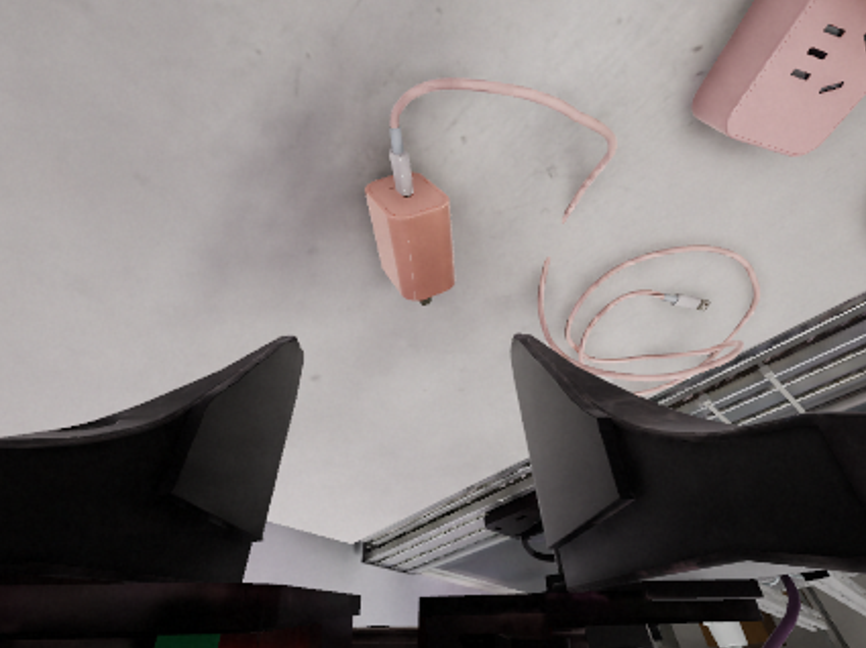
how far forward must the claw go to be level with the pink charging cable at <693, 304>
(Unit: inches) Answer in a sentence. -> The forward distance from the fingertips along the gripper's axis to the pink charging cable at <693, 304> is 2.6 in.
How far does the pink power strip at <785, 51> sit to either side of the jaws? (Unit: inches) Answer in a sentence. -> For the fingers to line up with the pink power strip at <785, 51>, the hand should shift 5.2 in right.
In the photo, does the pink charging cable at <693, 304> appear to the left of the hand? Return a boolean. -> false
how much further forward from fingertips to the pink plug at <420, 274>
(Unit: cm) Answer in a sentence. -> The pink plug at <420, 274> lies ahead of the gripper tips, along the gripper axis, by 4.1 cm.
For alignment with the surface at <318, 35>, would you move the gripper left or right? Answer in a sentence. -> Aligning the TCP with the surface at <318, 35> requires a shift to the left.
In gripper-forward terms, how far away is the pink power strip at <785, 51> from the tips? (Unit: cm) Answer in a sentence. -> Measured along the approach axis, the fingertips are short of the pink power strip at <785, 51> by 7.4 cm.
